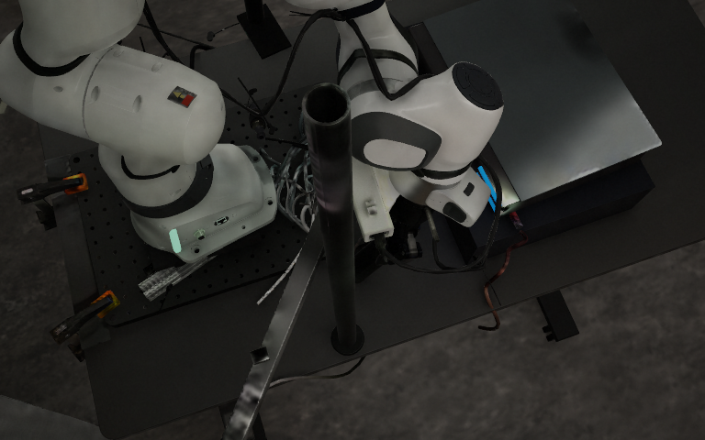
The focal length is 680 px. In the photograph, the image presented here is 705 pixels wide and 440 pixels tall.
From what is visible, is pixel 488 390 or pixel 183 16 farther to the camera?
pixel 183 16

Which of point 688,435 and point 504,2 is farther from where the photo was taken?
point 688,435

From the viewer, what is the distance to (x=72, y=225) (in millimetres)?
1099

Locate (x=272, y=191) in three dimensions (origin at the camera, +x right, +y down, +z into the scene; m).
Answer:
(-0.125, -0.045, 1.063)

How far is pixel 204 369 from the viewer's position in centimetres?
102.6

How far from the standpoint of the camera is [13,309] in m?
2.021

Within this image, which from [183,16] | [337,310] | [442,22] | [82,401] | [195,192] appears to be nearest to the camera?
[337,310]

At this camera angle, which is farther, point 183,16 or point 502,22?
point 183,16

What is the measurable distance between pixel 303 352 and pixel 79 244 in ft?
1.311

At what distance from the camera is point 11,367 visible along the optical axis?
1958 mm

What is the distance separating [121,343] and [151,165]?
15.66 inches

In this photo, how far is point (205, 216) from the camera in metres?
0.972

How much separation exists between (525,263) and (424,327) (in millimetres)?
197

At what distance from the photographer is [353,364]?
1.991 metres

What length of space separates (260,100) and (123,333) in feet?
1.461

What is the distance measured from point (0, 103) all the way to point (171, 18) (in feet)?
2.102

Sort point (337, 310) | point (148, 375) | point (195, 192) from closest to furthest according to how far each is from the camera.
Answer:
point (337, 310) < point (195, 192) < point (148, 375)

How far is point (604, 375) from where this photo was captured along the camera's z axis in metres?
2.002

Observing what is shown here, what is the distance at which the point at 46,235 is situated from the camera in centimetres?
211.0

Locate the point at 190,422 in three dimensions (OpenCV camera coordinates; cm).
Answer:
(-45.6, 56.9, 191.7)

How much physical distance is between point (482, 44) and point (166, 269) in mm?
605

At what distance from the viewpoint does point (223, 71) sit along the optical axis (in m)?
1.212

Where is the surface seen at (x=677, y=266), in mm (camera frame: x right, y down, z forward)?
(1017, 145, 2136)
